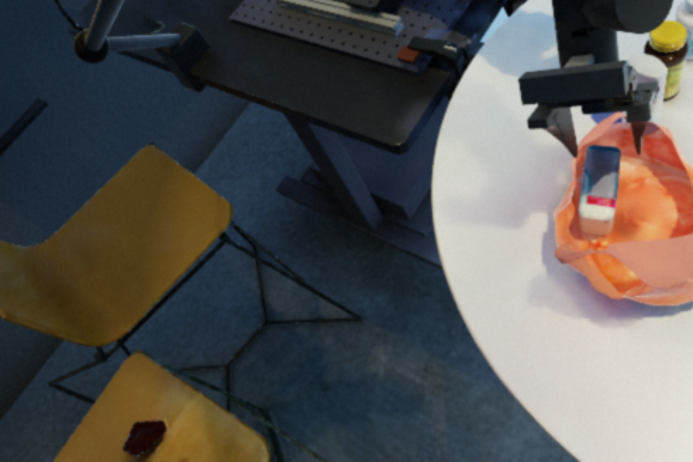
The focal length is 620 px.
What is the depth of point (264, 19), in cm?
122.0
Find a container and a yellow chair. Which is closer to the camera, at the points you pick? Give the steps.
Container: pixel (599, 221), depth: about 70.7 cm
Yellow chair: pixel (126, 395), depth: about 123.8 cm
Depths: 70.7 < 123.8
Answer: container
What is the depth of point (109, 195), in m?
1.568
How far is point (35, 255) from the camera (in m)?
1.494
